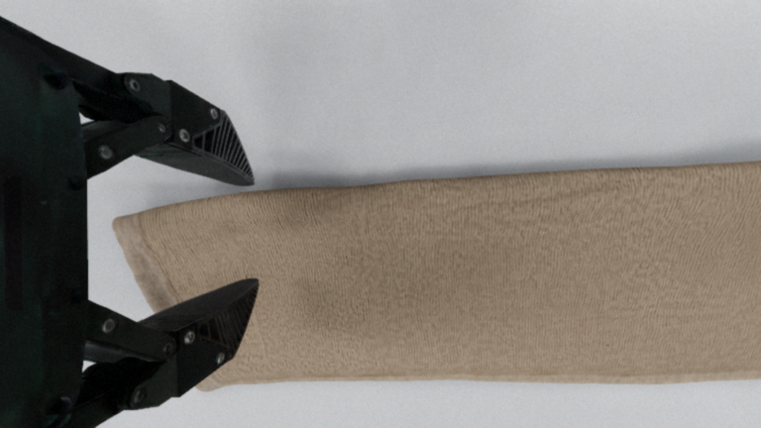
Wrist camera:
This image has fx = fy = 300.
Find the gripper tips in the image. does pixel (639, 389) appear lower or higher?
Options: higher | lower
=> lower
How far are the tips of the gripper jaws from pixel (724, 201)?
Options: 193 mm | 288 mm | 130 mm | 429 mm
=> 288 mm
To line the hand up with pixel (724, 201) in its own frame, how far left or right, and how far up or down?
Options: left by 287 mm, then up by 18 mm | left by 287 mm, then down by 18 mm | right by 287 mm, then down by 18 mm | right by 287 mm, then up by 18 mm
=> right by 287 mm, then up by 18 mm
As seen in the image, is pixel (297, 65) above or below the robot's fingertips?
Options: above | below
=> above
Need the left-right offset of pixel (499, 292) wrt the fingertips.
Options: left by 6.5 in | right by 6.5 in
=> right by 6.5 in
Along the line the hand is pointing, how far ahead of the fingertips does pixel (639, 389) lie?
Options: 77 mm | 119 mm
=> 77 mm
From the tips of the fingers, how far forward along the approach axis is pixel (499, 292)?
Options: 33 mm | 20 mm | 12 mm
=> 33 mm
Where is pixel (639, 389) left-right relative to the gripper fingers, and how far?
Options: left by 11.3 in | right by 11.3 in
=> right by 11.3 in
